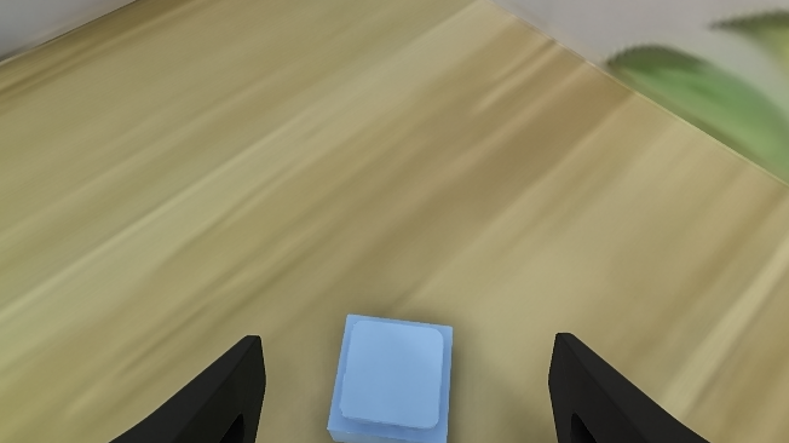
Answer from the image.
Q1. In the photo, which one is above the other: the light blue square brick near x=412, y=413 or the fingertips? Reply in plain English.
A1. In the photo, the fingertips are above the light blue square brick near x=412, y=413.

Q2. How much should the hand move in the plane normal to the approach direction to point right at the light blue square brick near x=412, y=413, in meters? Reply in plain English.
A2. Aligning the claw with the light blue square brick near x=412, y=413 in the end effector's frame takes 0.002 m right and 0.034 m down.

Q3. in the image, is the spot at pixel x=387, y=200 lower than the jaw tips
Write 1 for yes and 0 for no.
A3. 0.

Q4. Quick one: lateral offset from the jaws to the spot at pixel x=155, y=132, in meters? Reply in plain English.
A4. The sideways correction needed to align the end effector with the spot at pixel x=155, y=132 is 0.108 m left.

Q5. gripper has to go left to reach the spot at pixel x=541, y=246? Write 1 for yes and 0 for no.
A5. 0

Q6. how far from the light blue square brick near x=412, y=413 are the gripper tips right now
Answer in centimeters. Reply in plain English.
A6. Measured from the fingertips, the light blue square brick near x=412, y=413 is 3.7 cm away.

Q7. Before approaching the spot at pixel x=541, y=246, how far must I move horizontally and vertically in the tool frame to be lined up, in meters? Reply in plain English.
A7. The sideways and vertical offset from the gripper's axis to the spot at pixel x=541, y=246 is 0.049 m right and 0.026 m down.

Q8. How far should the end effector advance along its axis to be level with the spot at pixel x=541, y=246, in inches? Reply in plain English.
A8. Along the gripper's pointing direction, the spot at pixel x=541, y=246 lies ahead of the fingertips by 3.2 in.

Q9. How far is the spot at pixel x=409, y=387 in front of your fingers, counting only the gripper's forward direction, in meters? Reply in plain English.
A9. In the gripper's forward direction, the gap from the tips to the spot at pixel x=409, y=387 measures 0.019 m.

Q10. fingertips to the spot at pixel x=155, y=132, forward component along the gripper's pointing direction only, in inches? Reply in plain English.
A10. The remaining forward travel before the fingers are even with the spot at pixel x=155, y=132 is 4.8 in.

